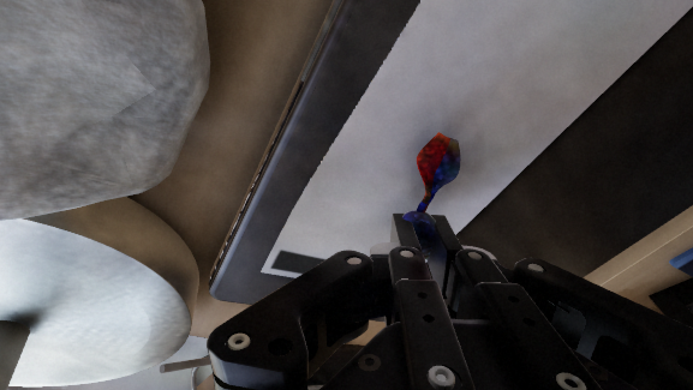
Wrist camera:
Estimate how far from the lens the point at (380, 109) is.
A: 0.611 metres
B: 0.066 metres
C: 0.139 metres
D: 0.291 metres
C: 0.139 metres
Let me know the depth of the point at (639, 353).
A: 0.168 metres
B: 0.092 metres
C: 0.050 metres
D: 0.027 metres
B: 0.092 metres
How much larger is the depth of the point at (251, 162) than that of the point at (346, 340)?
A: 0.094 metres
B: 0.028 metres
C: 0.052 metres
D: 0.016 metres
C: 0.052 metres
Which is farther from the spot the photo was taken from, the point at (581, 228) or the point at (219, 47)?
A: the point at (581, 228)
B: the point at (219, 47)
A: the point at (581, 228)
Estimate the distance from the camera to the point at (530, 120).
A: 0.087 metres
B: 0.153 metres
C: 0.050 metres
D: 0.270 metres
B: 0.153 metres
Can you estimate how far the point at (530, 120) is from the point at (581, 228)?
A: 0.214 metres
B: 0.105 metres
B: 0.105 metres
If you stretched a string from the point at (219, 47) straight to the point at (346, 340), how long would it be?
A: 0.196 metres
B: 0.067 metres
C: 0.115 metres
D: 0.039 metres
C: 0.115 metres
